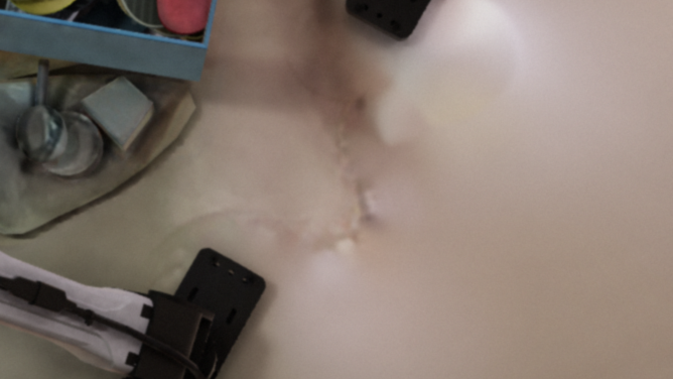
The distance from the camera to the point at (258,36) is 1.3 meters.
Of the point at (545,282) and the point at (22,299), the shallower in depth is the point at (22,299).
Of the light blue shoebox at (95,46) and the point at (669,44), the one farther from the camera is the point at (669,44).
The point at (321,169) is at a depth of 1.3 meters.
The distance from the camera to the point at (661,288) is 1.3 meters.
